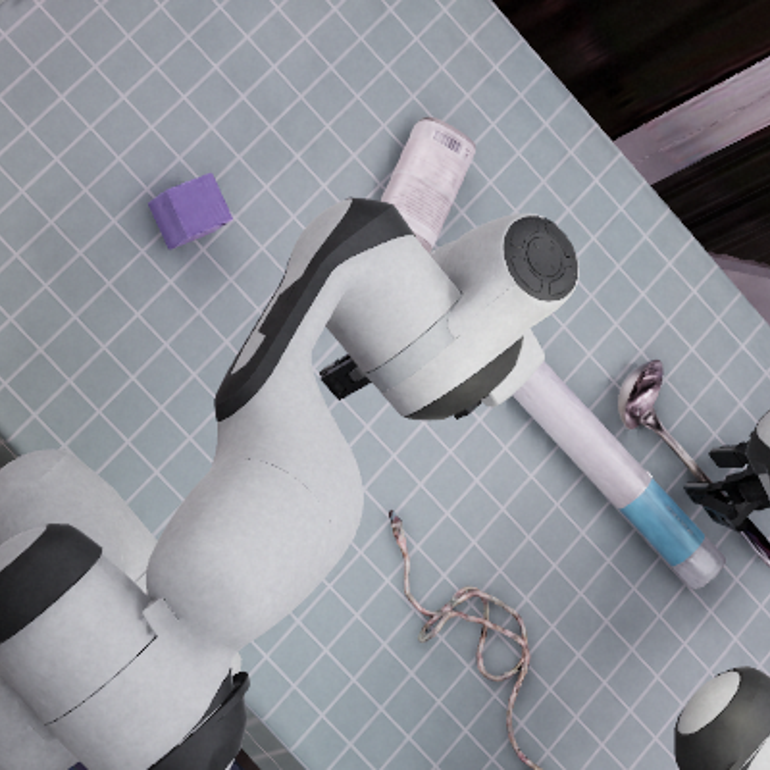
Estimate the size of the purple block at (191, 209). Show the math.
Real size: about 6.8 cm
Edge pixels: (158, 225), (223, 196)
Apparent size = sqrt((223 - 158)^2 + (225 - 196)^2) = 71 px
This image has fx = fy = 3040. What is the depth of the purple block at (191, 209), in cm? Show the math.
Depth = focal length * real size / apparent size = 3040 * 6.8 / 71 = 291.2 cm
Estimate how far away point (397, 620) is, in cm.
289.4
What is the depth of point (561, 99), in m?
3.100
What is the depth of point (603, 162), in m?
3.110
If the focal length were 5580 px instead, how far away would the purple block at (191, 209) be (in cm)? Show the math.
Depth = focal length * real size / apparent size = 5580 * 6.8 / 71 = 534.4 cm
